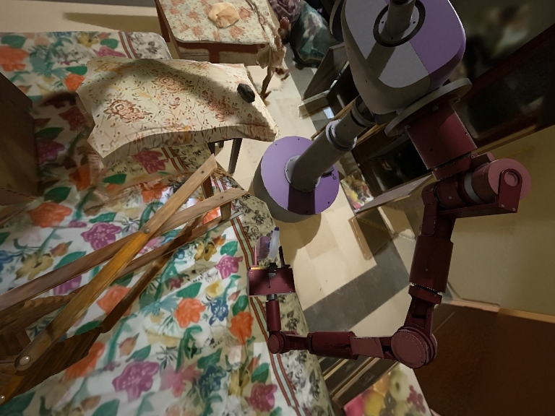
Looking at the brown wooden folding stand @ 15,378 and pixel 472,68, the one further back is pixel 472,68.
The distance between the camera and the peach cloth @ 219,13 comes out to 116 centimetres.
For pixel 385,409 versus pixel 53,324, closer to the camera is pixel 53,324.
